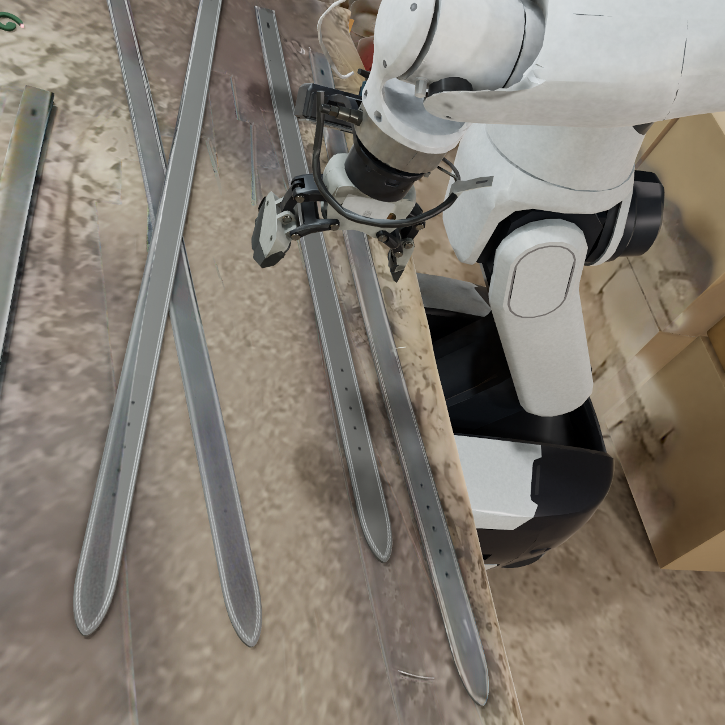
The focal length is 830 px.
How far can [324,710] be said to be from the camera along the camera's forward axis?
0.713m

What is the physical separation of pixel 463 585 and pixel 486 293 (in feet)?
3.601

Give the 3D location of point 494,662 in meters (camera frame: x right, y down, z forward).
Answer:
(0.127, 0.290, 0.801)

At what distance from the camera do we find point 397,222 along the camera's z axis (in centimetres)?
61.5

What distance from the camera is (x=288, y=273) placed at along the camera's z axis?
3.348ft

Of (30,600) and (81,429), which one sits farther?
(81,429)

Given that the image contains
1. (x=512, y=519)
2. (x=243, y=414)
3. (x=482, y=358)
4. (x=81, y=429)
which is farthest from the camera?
(x=482, y=358)

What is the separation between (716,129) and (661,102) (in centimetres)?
153.7

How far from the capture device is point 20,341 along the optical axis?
82.0 cm

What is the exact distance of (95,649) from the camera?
2.204 ft

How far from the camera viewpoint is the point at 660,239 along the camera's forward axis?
2003 millimetres

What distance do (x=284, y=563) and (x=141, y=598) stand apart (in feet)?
0.447

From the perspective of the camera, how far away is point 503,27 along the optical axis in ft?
1.786

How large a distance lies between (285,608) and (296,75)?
860 mm

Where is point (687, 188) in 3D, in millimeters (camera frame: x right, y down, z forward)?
(764, -410, 1948)

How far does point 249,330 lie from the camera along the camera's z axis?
0.936 meters

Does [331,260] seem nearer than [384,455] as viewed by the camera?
No

